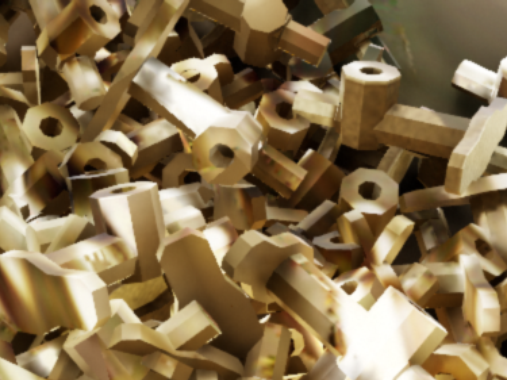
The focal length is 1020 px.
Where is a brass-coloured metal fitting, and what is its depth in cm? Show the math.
Location: (242, 146)
Edge pixels: (122, 64), (293, 161)
Size in pixels = √((293 - 122)² + (161 - 64)²) = 197 px
Real size ≈ 4.5 cm
Depth = focal length × real size / size in pixels = 1020 × 4.5 / 197 = 23.3 cm
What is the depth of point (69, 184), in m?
0.231
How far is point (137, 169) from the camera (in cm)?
24.8
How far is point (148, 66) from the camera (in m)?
0.232
